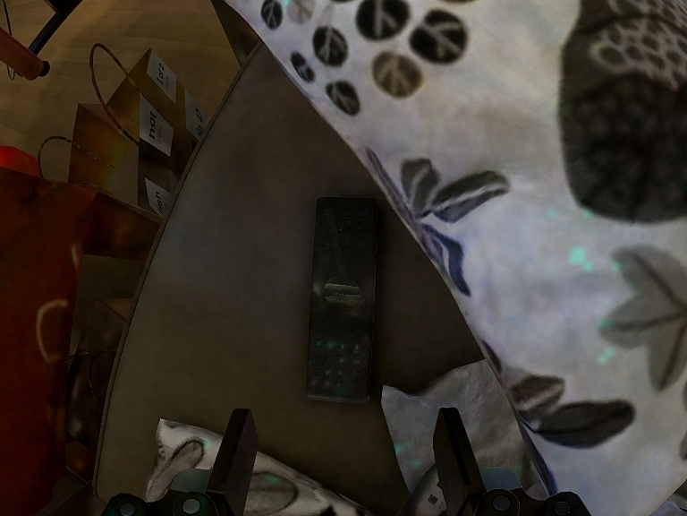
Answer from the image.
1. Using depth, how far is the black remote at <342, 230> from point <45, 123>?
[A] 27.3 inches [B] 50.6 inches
B
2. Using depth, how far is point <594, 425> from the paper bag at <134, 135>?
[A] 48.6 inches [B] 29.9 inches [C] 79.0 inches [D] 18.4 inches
B
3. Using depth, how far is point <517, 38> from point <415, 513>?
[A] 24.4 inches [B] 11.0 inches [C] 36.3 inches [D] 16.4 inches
B
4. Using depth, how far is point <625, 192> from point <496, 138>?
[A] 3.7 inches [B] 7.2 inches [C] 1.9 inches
C
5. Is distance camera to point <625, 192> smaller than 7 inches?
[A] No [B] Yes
B
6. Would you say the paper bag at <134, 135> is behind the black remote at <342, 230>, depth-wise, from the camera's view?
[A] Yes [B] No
A
